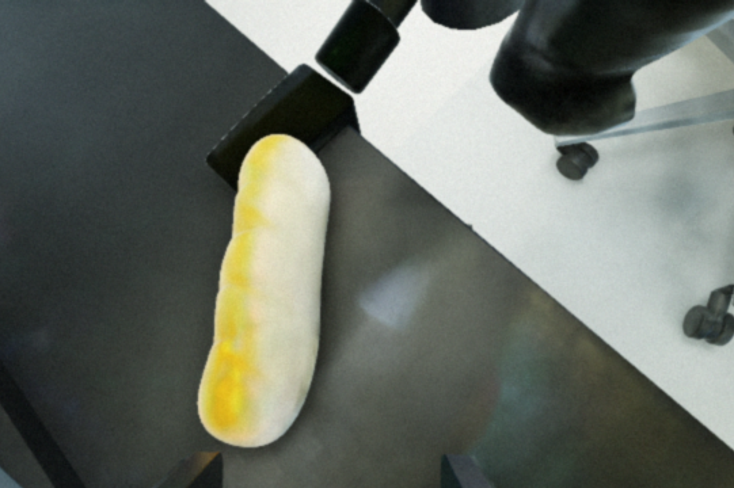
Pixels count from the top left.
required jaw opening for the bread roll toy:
32 millimeters.
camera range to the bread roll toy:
121 millimeters.
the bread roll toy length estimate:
95 millimeters.
